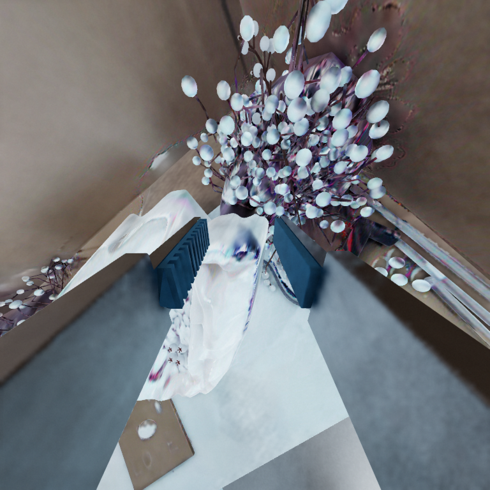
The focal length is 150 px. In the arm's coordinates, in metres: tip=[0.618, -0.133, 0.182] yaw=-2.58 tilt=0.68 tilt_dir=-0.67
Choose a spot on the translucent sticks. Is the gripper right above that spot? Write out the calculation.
Translucent sticks: pixel (443, 281)
Where the gripper would land: (270, 257)
Offset right in the picture ≈ 0.239 m
Offset up in the picture ≈ -0.042 m
Picture right, in the arm's axes = (cos(yaw), sin(yaw)) = (cos(-2.58), sin(-2.58)) = (-0.846, -0.533)
Picture up, in the arm's axes = (-sin(yaw), cos(yaw)) = (0.533, -0.846)
Move = offset right × picture right + offset up × picture up = 0.239 × (-0.846, -0.533) + (-0.042) × (0.533, -0.846) = (-0.225, -0.092) m
Goal = tip + move = (0.618, -0.133) + (-0.225, -0.092) = (0.393, -0.225) m
Length of the move = √((-0.225)² + (-0.092)²) = 0.243 m
Lined up (within 0.02 m)? 0.243 ≥ 0.02, so no
